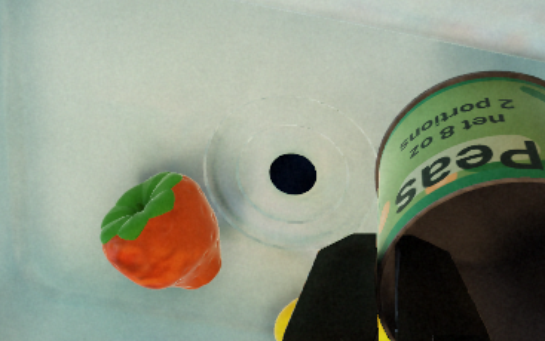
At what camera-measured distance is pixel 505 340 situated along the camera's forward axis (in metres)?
0.189

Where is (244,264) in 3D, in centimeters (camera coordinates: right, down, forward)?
(-1.1, 3.9, 29.8)

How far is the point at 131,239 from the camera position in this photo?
24.9cm

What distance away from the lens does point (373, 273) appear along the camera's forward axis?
0.152 meters

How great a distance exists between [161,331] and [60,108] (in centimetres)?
9.9

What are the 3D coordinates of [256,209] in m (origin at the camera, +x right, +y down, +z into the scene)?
(-0.006, 0.015, 0.287)

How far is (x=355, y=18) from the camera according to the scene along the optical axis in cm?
18.7

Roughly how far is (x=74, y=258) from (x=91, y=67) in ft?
0.276

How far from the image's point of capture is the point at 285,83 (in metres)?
0.259

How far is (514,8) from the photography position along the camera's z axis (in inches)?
7.05

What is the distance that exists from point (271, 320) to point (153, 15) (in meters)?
0.136

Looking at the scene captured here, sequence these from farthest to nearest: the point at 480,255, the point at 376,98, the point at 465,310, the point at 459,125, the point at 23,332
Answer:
the point at 23,332 → the point at 376,98 → the point at 480,255 → the point at 459,125 → the point at 465,310

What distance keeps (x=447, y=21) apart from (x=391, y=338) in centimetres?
8.2

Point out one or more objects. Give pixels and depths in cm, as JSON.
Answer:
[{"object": "red strawberry", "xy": [171, 240], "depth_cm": 25.0}]

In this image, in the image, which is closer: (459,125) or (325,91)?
(459,125)

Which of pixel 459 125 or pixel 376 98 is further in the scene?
pixel 376 98

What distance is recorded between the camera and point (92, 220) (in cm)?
29.6

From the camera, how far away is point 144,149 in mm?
278
